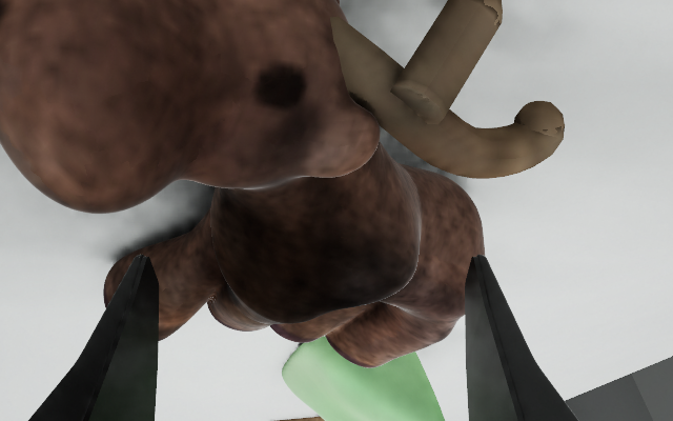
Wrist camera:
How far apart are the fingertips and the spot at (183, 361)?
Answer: My estimate: 23.5 centimeters.
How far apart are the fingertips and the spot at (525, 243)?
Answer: My estimate: 18.3 centimeters.
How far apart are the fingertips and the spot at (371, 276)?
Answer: My estimate: 2.1 centimeters.
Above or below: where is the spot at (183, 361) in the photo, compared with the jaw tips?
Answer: The spot at (183, 361) appears below the jaw tips in the photo.
